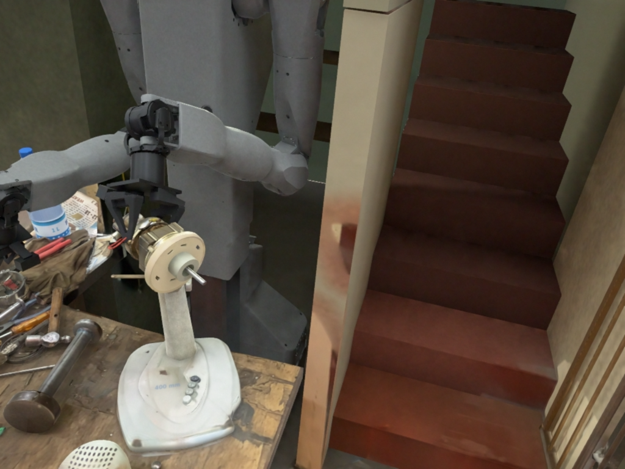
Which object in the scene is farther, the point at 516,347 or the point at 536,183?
the point at 536,183

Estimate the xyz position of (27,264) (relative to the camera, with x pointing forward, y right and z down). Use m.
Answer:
(1.039, -0.615, 0.064)

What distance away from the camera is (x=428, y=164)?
2253mm

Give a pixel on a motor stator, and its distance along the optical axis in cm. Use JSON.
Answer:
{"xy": [155, 234], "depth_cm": 78.1}

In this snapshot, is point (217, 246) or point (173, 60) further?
point (217, 246)

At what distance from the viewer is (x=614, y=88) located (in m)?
1.721

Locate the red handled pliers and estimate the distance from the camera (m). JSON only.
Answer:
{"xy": [43, 251], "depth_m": 1.281}

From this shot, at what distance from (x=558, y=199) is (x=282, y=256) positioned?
1.466 meters

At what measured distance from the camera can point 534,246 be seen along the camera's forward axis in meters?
2.019

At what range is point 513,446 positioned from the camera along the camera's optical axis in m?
1.610

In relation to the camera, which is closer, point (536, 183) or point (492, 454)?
point (492, 454)

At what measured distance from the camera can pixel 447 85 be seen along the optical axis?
2372mm

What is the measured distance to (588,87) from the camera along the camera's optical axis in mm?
2023

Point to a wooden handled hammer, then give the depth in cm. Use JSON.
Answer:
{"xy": [55, 322], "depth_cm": 106.6}

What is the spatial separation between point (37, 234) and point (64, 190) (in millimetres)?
334

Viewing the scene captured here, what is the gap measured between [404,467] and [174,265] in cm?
131.7

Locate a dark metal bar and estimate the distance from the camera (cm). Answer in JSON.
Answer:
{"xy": [27, 418], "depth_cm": 84.5}

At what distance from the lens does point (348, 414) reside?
5.474 feet

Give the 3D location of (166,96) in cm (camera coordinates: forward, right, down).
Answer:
(108.1, -32.7, -31.1)

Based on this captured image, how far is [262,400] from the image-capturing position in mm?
969

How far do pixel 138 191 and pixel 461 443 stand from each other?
1.347m
